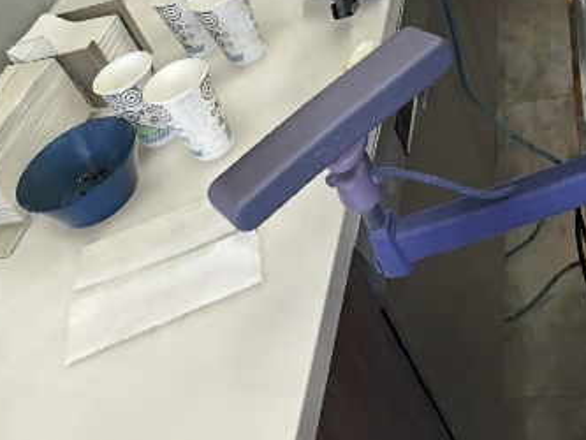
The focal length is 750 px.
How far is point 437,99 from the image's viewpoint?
49.85 inches

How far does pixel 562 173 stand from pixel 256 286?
15.98 inches

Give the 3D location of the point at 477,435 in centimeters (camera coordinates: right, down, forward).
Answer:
(29.1, 33.5, 122.6)

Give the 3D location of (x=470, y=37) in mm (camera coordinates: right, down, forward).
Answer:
(428, -441, 1777)

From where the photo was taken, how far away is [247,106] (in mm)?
1030

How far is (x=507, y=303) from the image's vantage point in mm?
1695

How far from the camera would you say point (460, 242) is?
0.485m

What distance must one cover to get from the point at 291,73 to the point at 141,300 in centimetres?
39.6

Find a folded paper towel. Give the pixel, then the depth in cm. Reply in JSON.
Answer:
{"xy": [217, 254], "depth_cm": 84.1}

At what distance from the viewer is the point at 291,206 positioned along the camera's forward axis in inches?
33.58

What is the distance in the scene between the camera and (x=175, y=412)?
72.0 cm

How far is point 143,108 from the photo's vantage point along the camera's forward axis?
0.991 meters

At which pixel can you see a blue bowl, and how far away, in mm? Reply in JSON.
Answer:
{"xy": [113, 143], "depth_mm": 1033}

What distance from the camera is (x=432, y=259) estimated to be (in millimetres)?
1111

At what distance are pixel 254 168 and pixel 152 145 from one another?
65.4 centimetres
